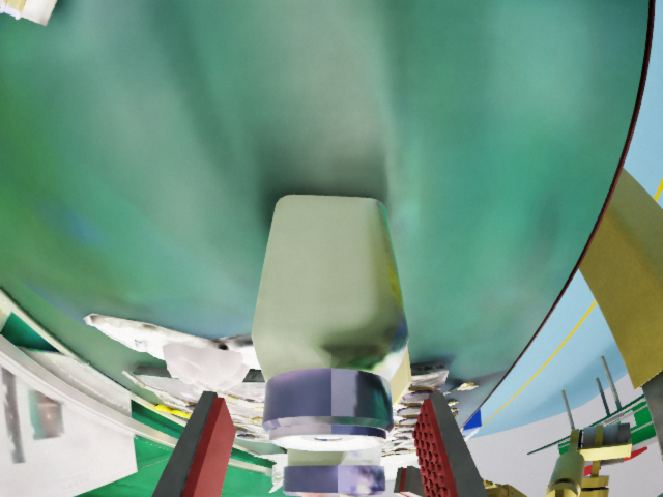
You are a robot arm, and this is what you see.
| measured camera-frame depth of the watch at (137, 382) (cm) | 32.4 |
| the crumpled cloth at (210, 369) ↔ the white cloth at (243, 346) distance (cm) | 3.9 |
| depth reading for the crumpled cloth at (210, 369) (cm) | 24.5 |
